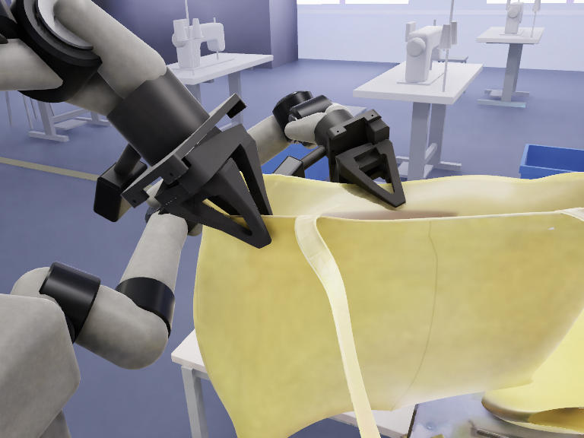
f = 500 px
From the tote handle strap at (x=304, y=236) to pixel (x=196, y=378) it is 1007 millimetres.
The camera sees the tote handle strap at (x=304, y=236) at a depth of 341 millimetres.
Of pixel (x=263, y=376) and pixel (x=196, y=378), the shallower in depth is pixel (x=263, y=376).
